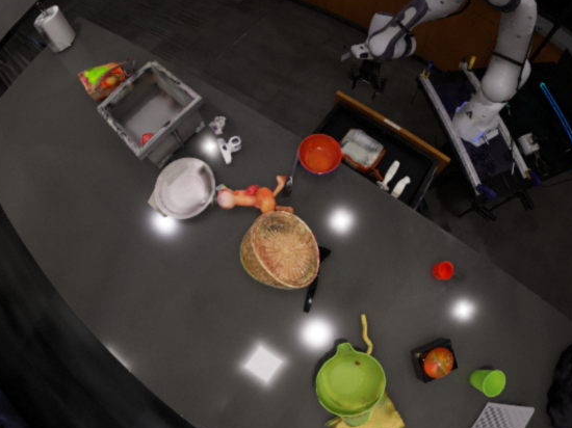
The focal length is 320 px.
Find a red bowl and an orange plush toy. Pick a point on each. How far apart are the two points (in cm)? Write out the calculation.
Red bowl: at (323, 151), depth ≈ 107.4 cm
Orange plush toy: at (262, 202), depth ≈ 93.4 cm
Offset in the image plane ≈ 25.0 cm
Depth offset = 107.4 - 93.4 = 14.0 cm
Total distance = √(offset in the image plane² + depth offset²) = √(25.0² + 14.0²) = 28.7 cm
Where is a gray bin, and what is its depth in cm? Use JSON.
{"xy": [133, 114], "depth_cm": 113.0}
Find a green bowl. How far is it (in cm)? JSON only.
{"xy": [339, 382], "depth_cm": 82.6}
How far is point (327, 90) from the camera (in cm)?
227.2
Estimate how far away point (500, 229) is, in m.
1.924
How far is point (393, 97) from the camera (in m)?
2.265
